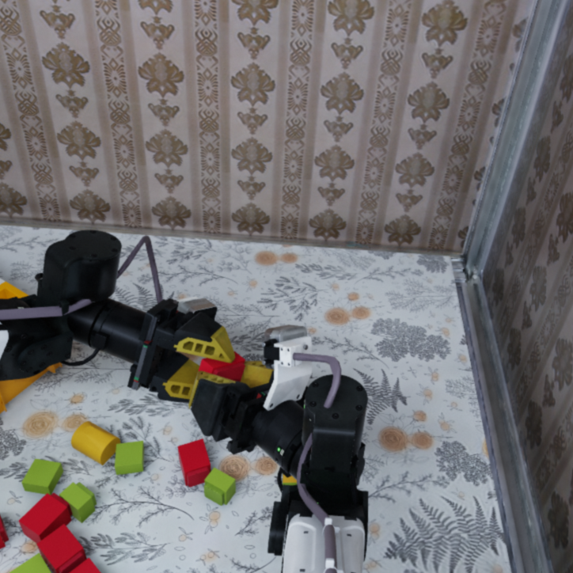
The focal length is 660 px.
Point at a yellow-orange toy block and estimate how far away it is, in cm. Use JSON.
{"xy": [104, 449], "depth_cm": 81.3}
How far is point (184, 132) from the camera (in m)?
1.087
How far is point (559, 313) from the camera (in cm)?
88.3
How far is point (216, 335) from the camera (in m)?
0.719
